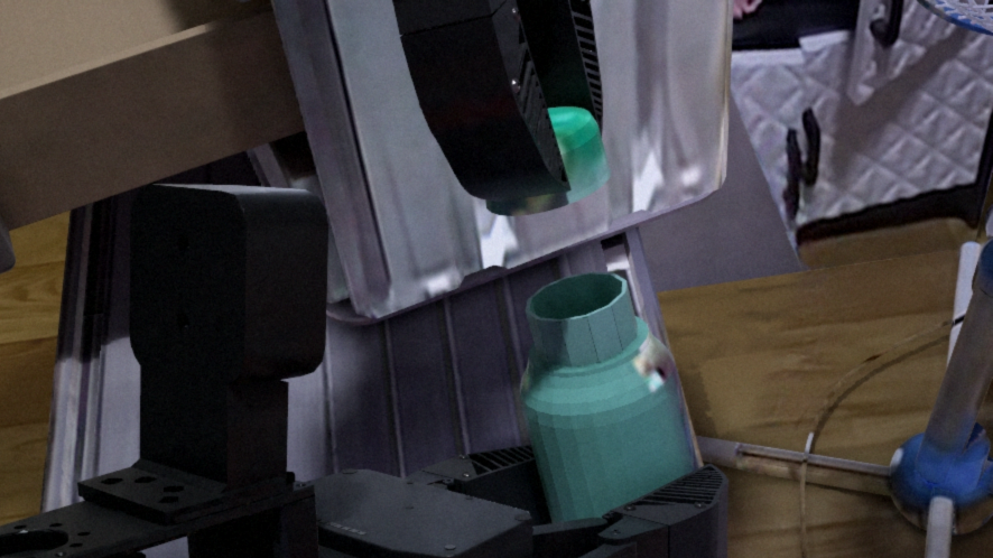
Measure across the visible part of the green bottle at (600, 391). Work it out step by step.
Actual size: about 5.2 cm
Edge pixels: (523, 412), (677, 372)
Size in pixels = sqrt((677 - 523)^2 + (412 - 372)^2) = 159 px
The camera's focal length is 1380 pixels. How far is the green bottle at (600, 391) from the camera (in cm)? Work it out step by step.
Distance = focal length * actual size / size in pixels = 1380 * 5.2 / 159 = 45.1 cm
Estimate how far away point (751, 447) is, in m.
1.420
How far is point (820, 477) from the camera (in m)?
1.387
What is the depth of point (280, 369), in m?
0.341
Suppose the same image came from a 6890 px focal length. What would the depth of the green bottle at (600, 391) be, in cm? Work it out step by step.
Distance = focal length * actual size / size in pixels = 6890 * 5.2 / 159 = 225.3 cm
